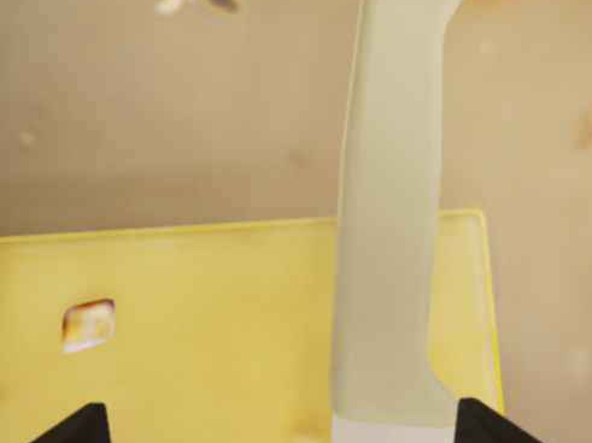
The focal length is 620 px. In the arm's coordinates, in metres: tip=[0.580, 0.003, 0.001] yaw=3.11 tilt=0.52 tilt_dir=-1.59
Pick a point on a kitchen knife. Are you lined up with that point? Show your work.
Kitchen knife: at (379, 409)
Going straight down, the gripper lands at: (285, 370)
Gap right in the image ~ 0.026 m
Gap up in the image ~ -0.008 m
Image right, in the arm's axes = (cos(yaw), sin(yaw)) = (cos(3.11), sin(3.11)) = (-1.000, 0.032)
Image up, in the arm's axes = (-sin(yaw), cos(yaw)) = (-0.032, -1.000)
Move = gap right * image right + gap up * image up = 0.026 * (-1.000, 0.032) + (-0.008) * (-0.032, -1.000) = (-0.026, 0.009) m
Target = tip + move = (0.580, 0.003) + (-0.026, 0.009) = (0.554, 0.012) m
Length of the move = sqrt((-0.026)**2 + 0.009**2) = 0.028 m
Lined up (within 0.02 m)? 0.028 >= 0.02, so no
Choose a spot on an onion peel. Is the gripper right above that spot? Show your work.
Onion peel: at (94, 320)
Going straight down, the gripper lands at: (285, 370)
Gap right in the image ~ -0.059 m
Gap up in the image ~ 0.016 m
Image right, in the arm's axes = (cos(yaw), sin(yaw)) = (cos(3.11), sin(3.11)) = (-1.000, 0.032)
Image up, in the arm's axes = (-sin(yaw), cos(yaw)) = (-0.032, -1.000)
Move = gap right * image right + gap up * image up = -0.059 * (-1.000, 0.032) + 0.016 * (-0.032, -1.000) = (0.058, -0.018) m
Target = tip + move = (0.580, 0.003) + (0.058, -0.018) = (0.638, -0.015) m
Length of the move = sqrt(0.058**2 + (-0.018)**2) = 0.061 m
Lined up (within 0.02 m)? 0.061 >= 0.02, so no
